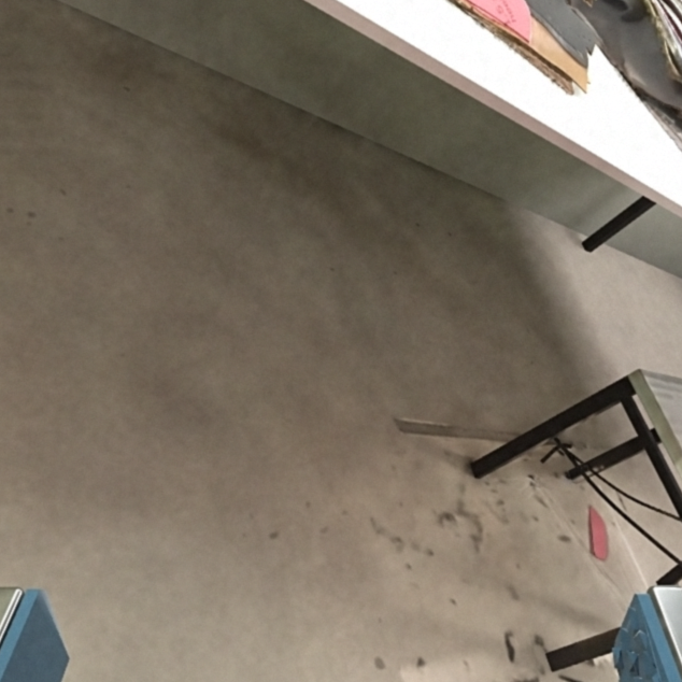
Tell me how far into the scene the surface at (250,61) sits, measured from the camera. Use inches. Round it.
I'd estimate 67in.

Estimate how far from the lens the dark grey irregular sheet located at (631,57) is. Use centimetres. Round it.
It's 93cm away.

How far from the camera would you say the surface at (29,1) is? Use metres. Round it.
Its depth is about 1.41m.

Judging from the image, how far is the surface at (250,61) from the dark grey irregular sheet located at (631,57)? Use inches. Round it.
40in

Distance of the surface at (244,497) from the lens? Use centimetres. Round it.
Depth: 109cm.

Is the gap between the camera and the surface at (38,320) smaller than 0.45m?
No.

